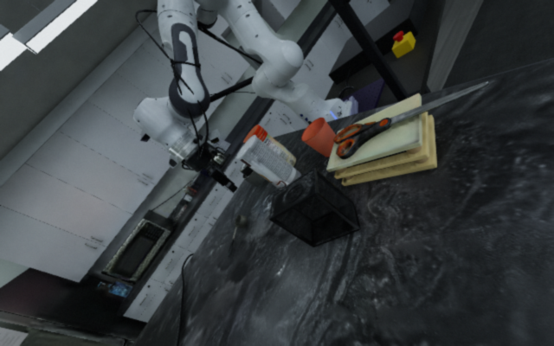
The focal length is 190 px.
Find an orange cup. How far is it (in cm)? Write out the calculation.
Pixel: (324, 137)
Opposite edges: (313, 148), (329, 125)
Size in pixels = √((329 − 313)² + (148 − 125)²) = 28 px
Physical size ≈ 6.6 cm
Distance from the camera = focal length × physical size ÷ size in pixels = 190 × 6.6 ÷ 28 = 44.8 cm
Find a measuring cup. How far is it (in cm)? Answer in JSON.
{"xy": [241, 223], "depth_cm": 61.8}
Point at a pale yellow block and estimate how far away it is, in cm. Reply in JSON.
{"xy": [401, 133], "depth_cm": 28.5}
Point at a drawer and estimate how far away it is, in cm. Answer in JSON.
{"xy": [212, 198], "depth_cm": 227.8}
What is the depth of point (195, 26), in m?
0.59
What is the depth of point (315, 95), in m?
0.76
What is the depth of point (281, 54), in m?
0.62
